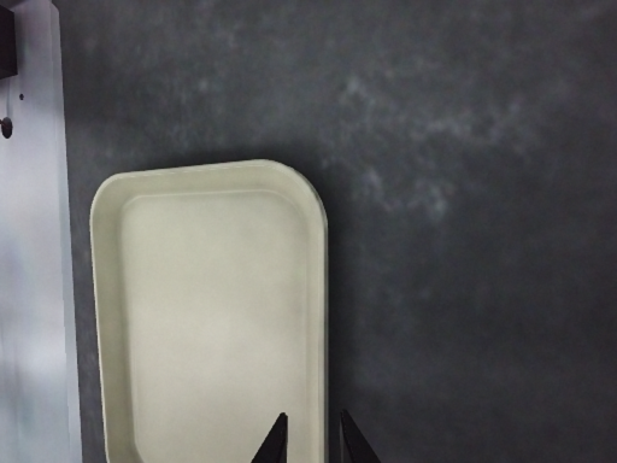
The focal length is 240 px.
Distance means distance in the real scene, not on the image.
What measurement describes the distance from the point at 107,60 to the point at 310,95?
6.47 inches

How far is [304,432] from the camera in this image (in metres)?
0.134

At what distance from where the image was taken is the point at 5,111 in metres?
0.220

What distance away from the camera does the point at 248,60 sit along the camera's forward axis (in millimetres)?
134

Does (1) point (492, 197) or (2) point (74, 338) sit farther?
(2) point (74, 338)

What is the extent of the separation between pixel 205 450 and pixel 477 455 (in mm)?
162

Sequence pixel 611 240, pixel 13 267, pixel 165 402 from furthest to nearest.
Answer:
1. pixel 13 267
2. pixel 165 402
3. pixel 611 240

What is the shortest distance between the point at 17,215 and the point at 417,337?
35.1cm

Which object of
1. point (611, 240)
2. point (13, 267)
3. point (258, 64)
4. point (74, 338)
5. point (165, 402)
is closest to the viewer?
point (611, 240)

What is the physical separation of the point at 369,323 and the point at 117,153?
20.9 cm

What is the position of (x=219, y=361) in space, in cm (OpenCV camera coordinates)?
(-5.6, 8.2, 15.1)

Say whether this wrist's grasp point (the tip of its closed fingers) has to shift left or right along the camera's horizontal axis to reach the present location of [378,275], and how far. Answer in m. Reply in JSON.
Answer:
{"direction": "right", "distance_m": 0.033}

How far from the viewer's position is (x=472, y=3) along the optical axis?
0.319ft

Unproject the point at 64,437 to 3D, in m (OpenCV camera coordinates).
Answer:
(-0.228, 0.192, 0.223)

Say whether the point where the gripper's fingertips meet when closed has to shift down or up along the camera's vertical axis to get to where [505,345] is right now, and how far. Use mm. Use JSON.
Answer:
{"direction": "up", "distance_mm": 31}

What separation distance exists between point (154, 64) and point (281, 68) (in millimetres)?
95

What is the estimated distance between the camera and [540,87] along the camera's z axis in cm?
9.2

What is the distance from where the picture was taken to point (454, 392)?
0.358 ft

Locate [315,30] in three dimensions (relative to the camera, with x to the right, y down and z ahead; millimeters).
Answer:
(3, -101, 120)

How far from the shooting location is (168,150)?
0.159m

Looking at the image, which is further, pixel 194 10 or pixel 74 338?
pixel 74 338

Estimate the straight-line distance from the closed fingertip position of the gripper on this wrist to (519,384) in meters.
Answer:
0.088

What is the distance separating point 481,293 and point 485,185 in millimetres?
46

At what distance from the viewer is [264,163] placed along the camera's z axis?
0.381 feet

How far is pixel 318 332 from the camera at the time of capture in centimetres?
11.2

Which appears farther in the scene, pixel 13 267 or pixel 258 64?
pixel 13 267

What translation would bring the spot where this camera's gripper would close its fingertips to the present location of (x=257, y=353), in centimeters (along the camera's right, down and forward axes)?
(-3.2, -0.7, 4.3)
